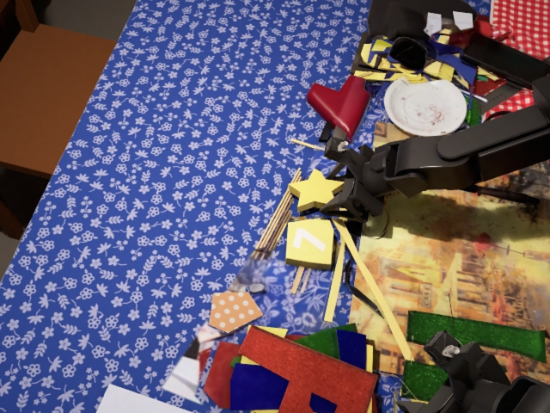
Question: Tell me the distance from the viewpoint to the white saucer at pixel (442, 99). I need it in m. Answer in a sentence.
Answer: The camera is 1.202 m from the white saucer at pixel (442, 99).

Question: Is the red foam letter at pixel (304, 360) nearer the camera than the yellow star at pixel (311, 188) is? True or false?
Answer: True.

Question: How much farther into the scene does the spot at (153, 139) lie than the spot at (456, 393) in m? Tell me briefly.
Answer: 0.439 m.

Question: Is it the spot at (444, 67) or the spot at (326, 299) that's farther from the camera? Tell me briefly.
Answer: The spot at (444, 67).

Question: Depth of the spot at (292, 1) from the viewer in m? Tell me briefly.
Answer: Roughly 1.328 m from the viewpoint.

